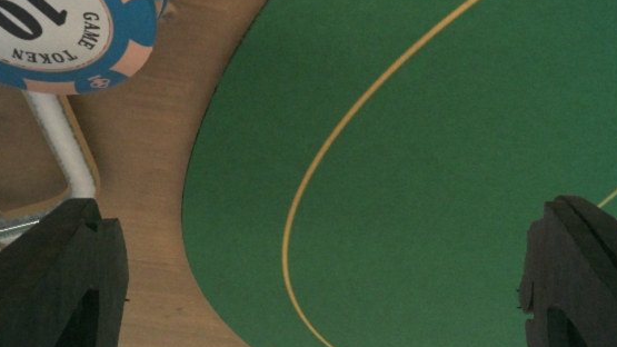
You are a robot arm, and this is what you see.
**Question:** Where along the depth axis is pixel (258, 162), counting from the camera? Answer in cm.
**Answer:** It's roughly 20.5 cm from the lens.

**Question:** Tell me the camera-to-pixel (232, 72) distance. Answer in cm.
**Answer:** 17.3 cm from the camera.

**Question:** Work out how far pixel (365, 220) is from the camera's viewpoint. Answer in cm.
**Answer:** That's 23.3 cm.

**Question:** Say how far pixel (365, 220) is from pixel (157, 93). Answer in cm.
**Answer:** Somewhere around 8.5 cm.

